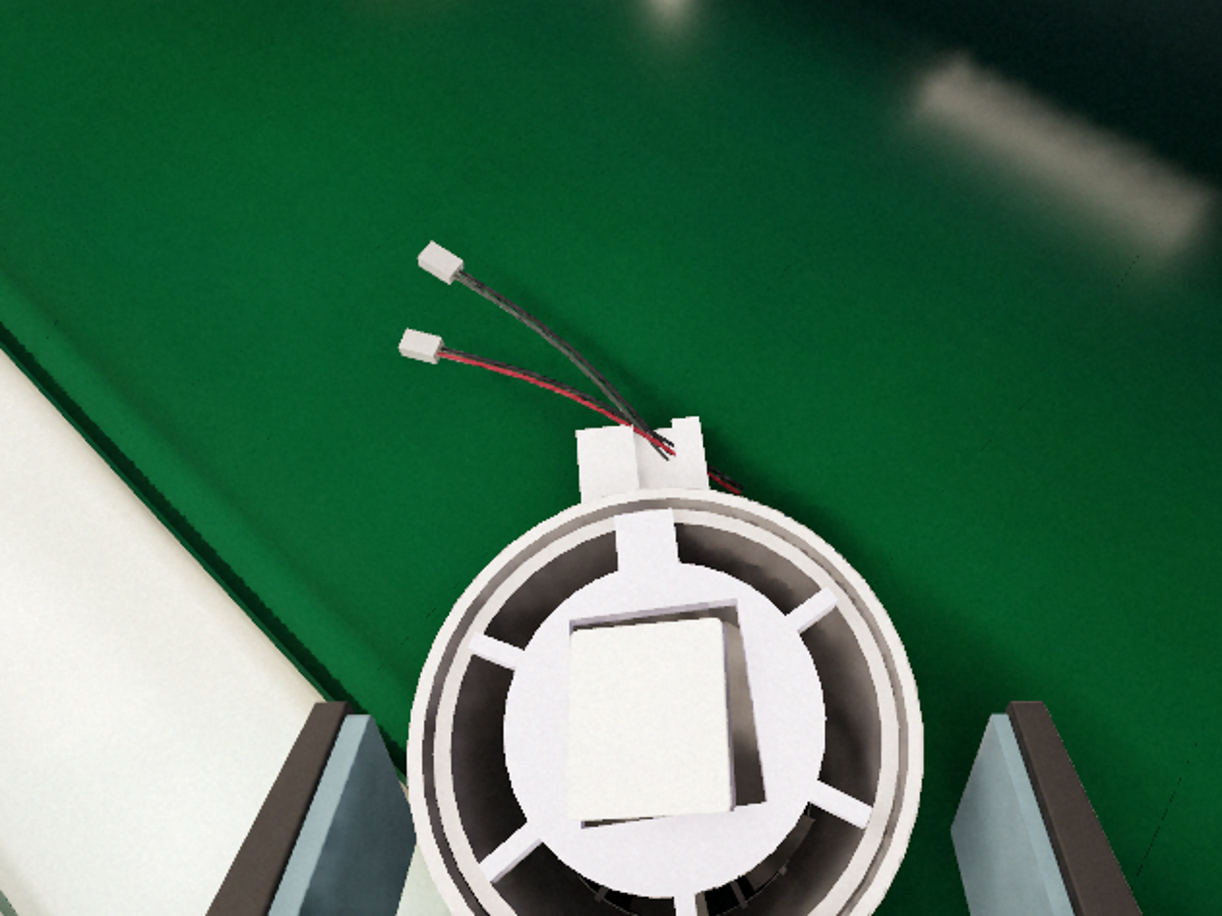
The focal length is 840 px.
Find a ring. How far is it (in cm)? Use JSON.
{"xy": [651, 580], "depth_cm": 10.5}
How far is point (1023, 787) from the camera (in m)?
0.095
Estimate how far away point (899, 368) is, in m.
0.187
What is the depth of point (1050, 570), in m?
0.165
